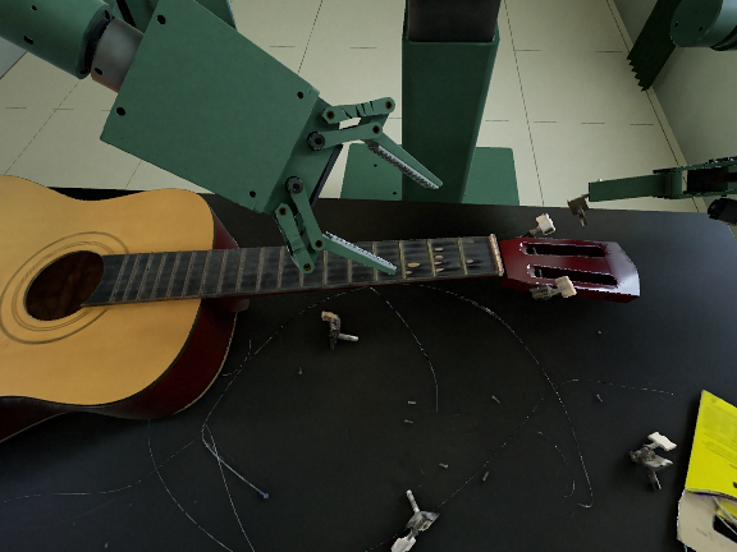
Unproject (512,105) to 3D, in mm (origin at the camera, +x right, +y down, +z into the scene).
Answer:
(719, -844, 1742)

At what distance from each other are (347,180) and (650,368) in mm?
934

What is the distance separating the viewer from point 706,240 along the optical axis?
0.47m

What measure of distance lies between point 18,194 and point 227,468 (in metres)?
0.43

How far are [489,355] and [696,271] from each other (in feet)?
1.02

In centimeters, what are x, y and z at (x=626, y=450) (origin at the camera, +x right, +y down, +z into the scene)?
(27.3, 18.4, 36.4)

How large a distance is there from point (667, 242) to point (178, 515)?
68.1 centimetres

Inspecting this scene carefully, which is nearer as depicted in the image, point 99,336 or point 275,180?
point 275,180

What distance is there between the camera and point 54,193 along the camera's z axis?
0.48m

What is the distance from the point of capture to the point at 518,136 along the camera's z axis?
1635 millimetres

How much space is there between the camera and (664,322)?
42.5 cm

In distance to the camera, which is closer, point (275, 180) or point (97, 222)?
point (275, 180)

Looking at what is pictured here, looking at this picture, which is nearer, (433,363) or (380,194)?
(433,363)

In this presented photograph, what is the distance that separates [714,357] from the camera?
1.314ft

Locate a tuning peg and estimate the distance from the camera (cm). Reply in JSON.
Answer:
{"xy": [645, 452], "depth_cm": 34.3}

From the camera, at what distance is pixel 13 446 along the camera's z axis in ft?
1.39

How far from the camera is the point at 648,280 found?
454mm

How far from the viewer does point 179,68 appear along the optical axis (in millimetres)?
211
